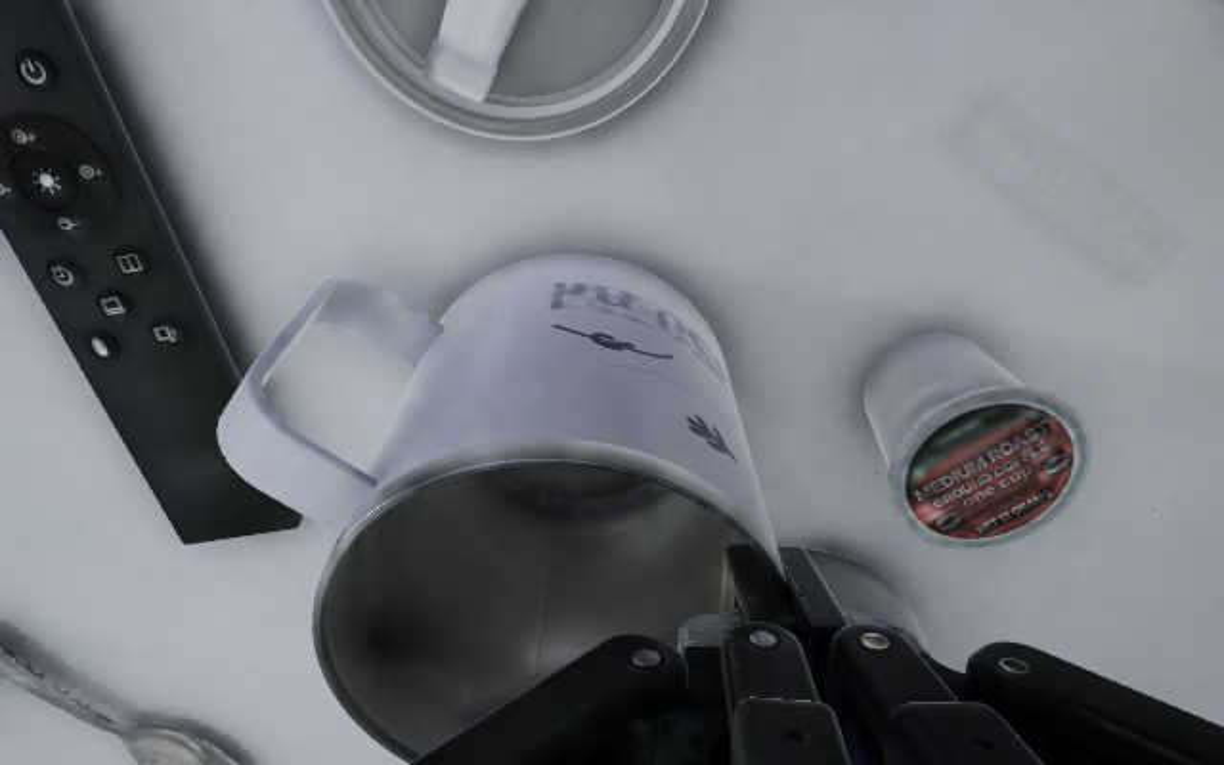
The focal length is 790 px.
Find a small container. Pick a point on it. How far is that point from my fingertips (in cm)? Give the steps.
Where the fingertips would meet: at (759, 587), depth ≈ 16.6 cm
Small container: at (970, 440), depth ≈ 19.1 cm
Forward = object depth − fingertip depth = 19.1 − 16.6 = 2.5 cm
Right of the fingertips ≈ 5.6 cm
Down from the fingertips ≈ -2.9 cm
Total distance = √(forward² + right² + down²) = √(2.5² + 5.6² + (-2.9)²) = 6.8 cm
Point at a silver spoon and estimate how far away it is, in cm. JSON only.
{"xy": [150, 737], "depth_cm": 30.2}
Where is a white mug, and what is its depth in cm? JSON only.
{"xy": [519, 435], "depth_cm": 13.0}
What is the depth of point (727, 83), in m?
0.194
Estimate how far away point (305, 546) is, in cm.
26.3
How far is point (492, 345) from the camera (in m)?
0.164
